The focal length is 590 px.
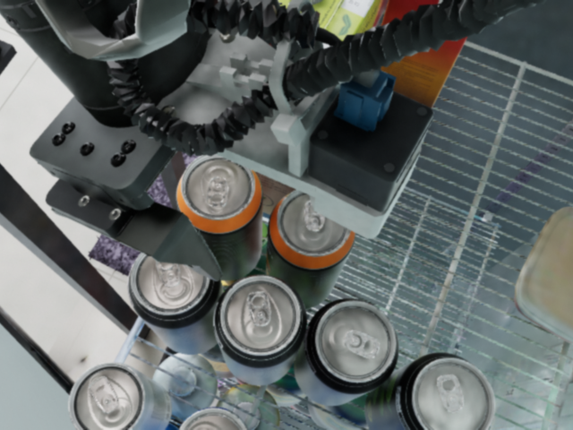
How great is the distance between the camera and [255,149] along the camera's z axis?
0.200 meters

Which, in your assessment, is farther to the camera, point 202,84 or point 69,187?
point 69,187

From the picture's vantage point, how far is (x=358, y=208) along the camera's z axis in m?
0.193

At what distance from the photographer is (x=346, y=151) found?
6.86 inches

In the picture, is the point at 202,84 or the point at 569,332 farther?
the point at 569,332

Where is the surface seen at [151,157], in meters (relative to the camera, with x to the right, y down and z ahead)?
(-0.047, -0.020, 0.205)

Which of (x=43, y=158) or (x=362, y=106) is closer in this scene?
(x=362, y=106)

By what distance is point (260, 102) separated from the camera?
6.64 inches

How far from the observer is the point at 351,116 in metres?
0.172

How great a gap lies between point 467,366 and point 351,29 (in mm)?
249

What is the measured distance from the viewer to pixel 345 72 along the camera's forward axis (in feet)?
0.476

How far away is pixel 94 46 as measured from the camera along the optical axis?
0.529 feet

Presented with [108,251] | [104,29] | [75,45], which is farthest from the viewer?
[108,251]

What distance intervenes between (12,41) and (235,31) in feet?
6.916

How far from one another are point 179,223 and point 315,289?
27.6cm

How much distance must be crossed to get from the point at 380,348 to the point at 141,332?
129.9 centimetres

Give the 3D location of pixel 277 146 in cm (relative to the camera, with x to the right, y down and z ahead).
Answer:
(-0.3, -2.3, 20.1)

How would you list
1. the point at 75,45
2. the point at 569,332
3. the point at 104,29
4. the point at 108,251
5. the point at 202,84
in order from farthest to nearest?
the point at 108,251, the point at 569,332, the point at 202,84, the point at 104,29, the point at 75,45

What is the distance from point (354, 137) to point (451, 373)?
0.880 ft

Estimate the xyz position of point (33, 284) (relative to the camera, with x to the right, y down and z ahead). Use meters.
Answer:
(-0.727, 0.199, 1.694)

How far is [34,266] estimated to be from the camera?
171.3 centimetres

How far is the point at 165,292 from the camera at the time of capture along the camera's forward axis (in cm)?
40.4

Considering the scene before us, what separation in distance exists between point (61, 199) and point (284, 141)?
0.120 m
